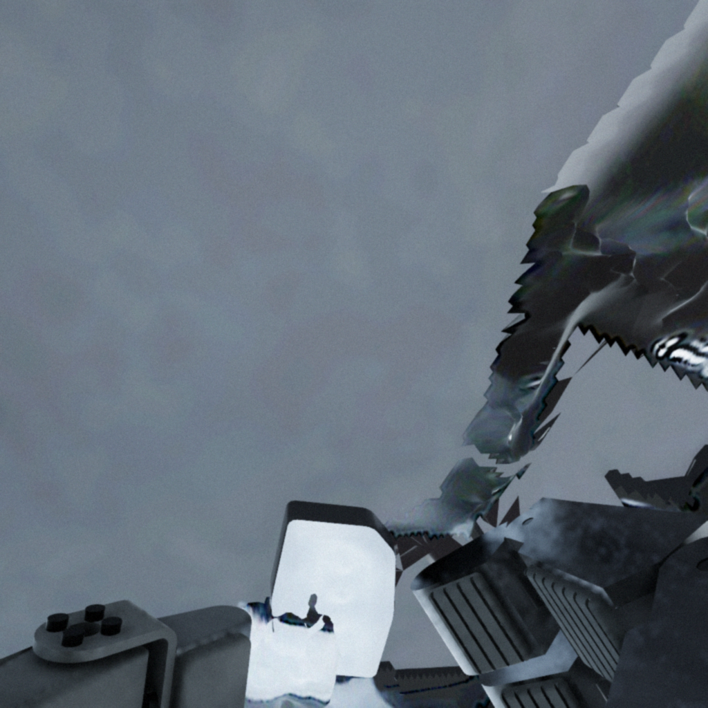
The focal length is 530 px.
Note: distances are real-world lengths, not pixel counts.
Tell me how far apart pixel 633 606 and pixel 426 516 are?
0.063 m

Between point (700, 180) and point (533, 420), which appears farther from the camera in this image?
point (533, 420)

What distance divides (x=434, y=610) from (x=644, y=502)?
0.067 m

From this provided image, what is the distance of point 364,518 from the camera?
0.132 meters

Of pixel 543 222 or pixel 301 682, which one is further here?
pixel 301 682

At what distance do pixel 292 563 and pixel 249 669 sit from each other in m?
0.032

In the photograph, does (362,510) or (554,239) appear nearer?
(554,239)

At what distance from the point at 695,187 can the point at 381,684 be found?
0.503 ft

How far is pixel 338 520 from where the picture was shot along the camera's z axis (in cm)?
12.9

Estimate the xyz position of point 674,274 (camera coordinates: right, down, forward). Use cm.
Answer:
(6.8, -1.7, 11.3)

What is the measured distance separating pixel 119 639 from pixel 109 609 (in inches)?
0.54

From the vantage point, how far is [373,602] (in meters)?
0.138

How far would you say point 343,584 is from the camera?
5.28 inches

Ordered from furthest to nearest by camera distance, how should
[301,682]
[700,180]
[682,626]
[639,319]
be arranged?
1. [301,682]
2. [639,319]
3. [700,180]
4. [682,626]

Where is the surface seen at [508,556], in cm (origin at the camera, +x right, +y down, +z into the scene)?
(3.5, 4.6, 12.0)

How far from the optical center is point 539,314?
11.0cm

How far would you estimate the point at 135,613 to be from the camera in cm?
11.2

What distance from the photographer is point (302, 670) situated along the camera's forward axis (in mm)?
136

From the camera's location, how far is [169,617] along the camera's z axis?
124 mm

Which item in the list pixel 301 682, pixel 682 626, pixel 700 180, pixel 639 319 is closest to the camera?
pixel 682 626

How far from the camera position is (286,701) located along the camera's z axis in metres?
0.162

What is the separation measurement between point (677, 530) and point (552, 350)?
4.4 cm

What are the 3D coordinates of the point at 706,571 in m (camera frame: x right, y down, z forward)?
(0.046, 0.028, 0.069)
